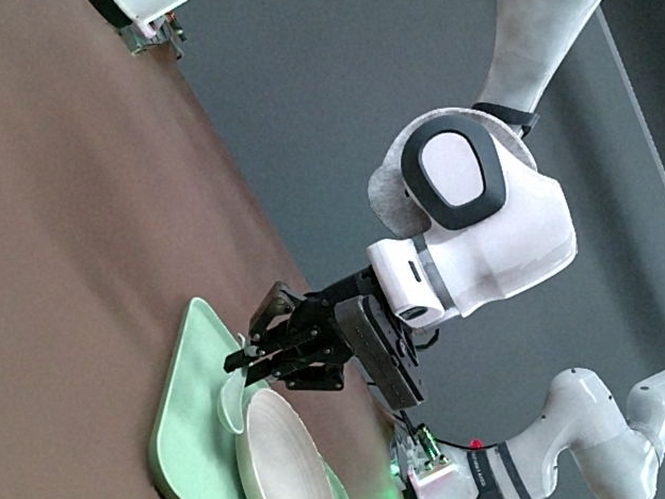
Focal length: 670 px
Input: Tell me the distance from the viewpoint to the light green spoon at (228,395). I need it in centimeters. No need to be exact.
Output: I'd estimate 65 centimeters.
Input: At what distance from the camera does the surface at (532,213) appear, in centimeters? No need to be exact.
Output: Somewhere near 58 centimeters.
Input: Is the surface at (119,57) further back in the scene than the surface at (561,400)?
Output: no
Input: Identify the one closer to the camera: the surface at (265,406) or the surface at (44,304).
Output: The surface at (44,304) sits closer.
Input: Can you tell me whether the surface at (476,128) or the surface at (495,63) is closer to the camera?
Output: It looks like the surface at (476,128) is nearer.
